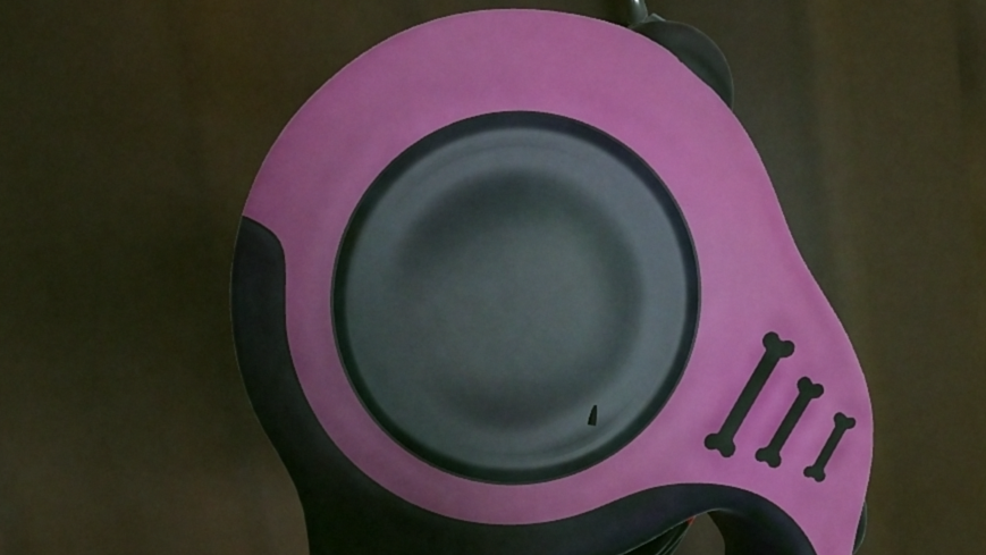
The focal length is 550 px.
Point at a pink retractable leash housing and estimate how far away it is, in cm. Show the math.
Position in the image: (583, 272)
Opposite edges: (279, 456), (843, 326)
Span in the image = sqrt((843 - 279)**2 + (456 - 326)**2) = 579 px
Real span ~ 7.8 cm
Distance from the camera = focal length * real span / span in the image = 550 * 7.8 / 579 = 7.4 cm
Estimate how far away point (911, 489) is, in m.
0.187
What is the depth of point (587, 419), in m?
0.074
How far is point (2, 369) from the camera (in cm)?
18.2
